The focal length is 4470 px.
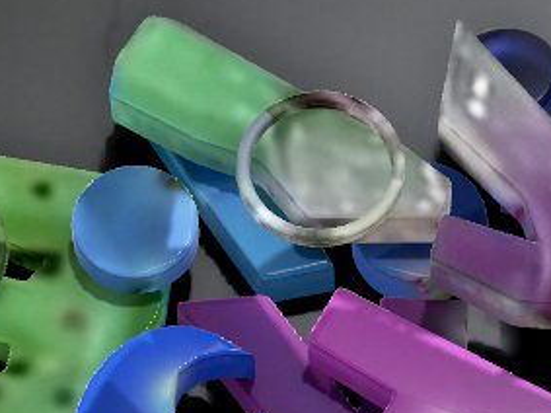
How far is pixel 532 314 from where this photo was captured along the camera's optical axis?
646mm

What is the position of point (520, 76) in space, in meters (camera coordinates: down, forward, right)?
(-0.020, 0.681, 0.037)

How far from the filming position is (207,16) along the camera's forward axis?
694mm

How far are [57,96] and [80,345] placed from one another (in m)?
0.047

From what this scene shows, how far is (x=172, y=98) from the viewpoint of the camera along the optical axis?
66.8 cm

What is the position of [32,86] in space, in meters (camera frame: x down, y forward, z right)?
(-0.018, 0.689, -0.038)

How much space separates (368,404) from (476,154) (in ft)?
0.130

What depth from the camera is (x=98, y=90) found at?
689 mm

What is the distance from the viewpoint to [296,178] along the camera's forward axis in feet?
2.169

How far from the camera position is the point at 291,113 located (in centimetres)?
66.5

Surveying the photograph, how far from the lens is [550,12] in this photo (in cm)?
69.3

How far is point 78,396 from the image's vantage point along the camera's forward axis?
0.656m

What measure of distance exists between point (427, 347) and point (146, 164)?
0.198 ft

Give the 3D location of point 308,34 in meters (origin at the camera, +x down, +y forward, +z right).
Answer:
(-0.027, 0.692, 0.005)

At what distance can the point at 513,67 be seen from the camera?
26.85 inches
